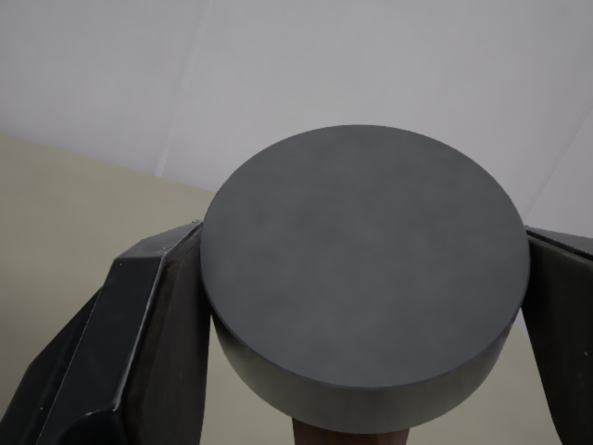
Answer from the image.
Q: Quick one: the spot at pixel (377, 247) nearer the lens than the spot at pixel (304, 99)?
A: Yes.
Q: Quick one: the spot at pixel (559, 14) nearer the lens than the tamper located at (309, 283)?
A: No.
Q: Quick one: the spot at pixel (149, 153) nearer the lens than the spot at pixel (289, 164)?
A: No.
Q: Quick one: the spot at pixel (582, 254) nearer the lens than the spot at pixel (82, 175)?
A: Yes.
Q: The tamper located at (309, 283) is how far from the spot at pixel (582, 254)? Answer in a sentence.
A: The vector from the spot at pixel (582, 254) to the tamper located at (309, 283) has a length of 3.6cm.
